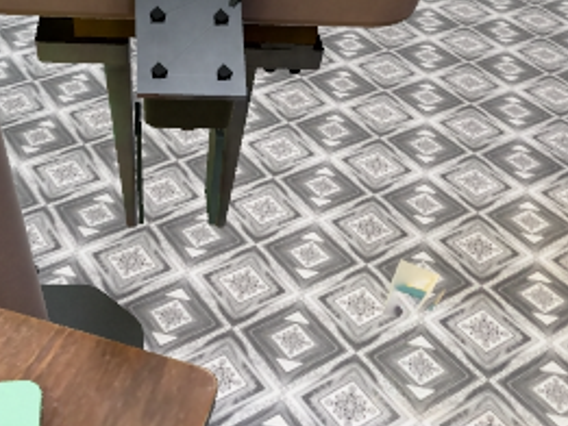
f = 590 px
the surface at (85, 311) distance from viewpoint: 1.140 m
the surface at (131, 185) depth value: 0.223 m
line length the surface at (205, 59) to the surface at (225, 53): 0.005 m
